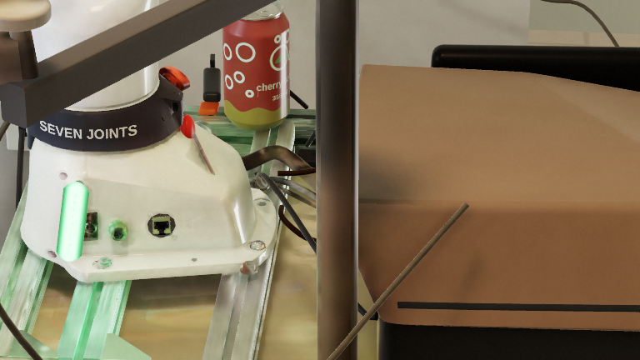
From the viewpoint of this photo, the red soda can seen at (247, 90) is 192 cm away.
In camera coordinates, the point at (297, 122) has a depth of 196 cm.
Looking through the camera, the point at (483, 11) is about 249 cm away.
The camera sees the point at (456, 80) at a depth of 172 cm.
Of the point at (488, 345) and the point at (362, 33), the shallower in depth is the point at (488, 345).
